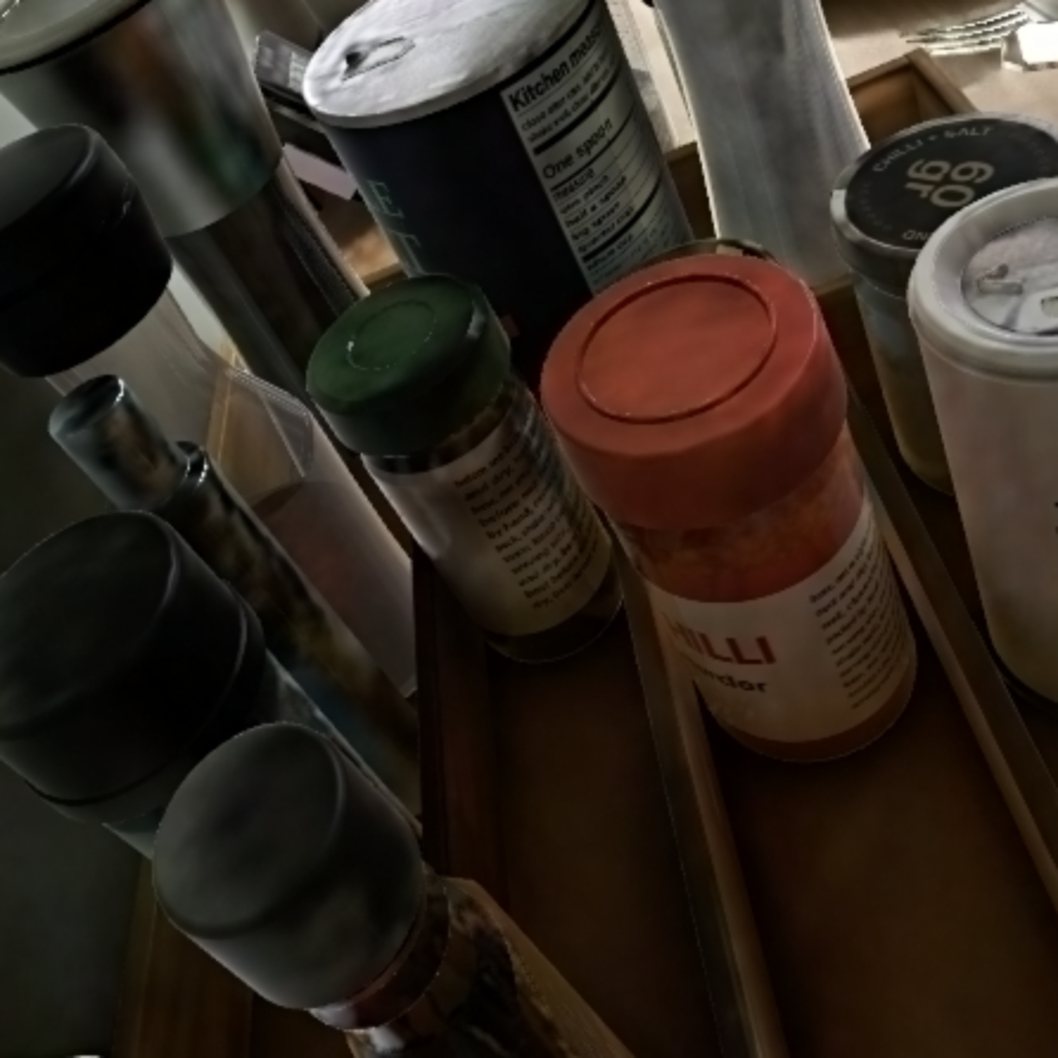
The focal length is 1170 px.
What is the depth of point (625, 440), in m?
0.21
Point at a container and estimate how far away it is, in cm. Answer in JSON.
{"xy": [321, 895], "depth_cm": 13.1}
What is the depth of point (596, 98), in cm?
29.9
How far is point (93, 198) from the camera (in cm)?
24.0
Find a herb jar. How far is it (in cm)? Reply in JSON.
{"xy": [468, 499], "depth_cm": 27.9}
